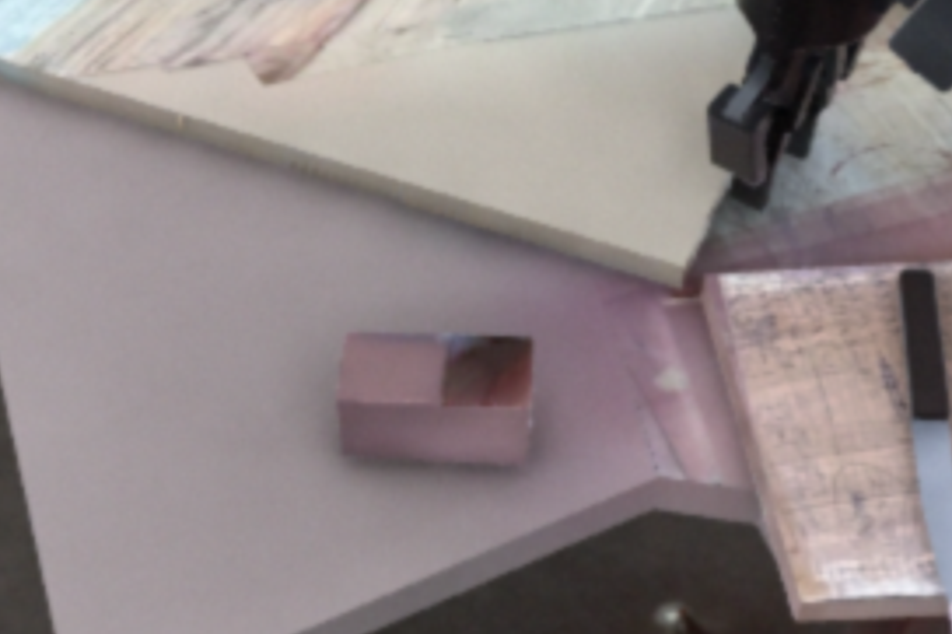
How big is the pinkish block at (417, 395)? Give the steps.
Real size: about 9.5 cm
Edge pixels: (336, 391), (531, 401)
Size in the image = sqrt((531 - 336)^2 + (401 - 391)^2) = 195 px
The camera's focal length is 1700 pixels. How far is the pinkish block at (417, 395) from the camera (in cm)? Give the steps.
Depth = focal length * real size / size in the image = 1700 * 9.5 / 195 = 82.8 cm
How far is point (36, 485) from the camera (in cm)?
87.0
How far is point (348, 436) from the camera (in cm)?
85.2
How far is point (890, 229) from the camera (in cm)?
93.8
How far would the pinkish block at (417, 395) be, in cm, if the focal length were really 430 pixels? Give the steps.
Depth = focal length * real size / size in the image = 430 * 9.5 / 195 = 20.9 cm
